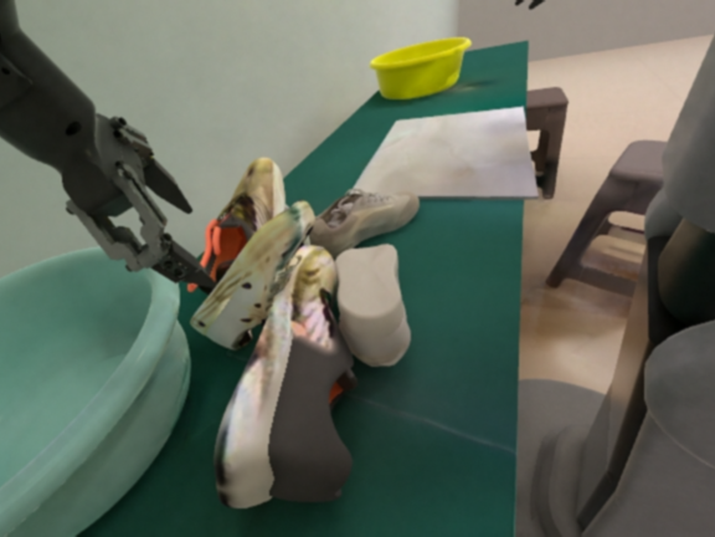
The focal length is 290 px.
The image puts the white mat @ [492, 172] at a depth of 667 mm.
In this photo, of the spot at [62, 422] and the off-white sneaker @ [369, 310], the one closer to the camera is the off-white sneaker @ [369, 310].
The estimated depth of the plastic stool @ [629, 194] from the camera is 1032 mm.
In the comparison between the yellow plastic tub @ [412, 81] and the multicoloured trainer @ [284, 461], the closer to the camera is the multicoloured trainer.
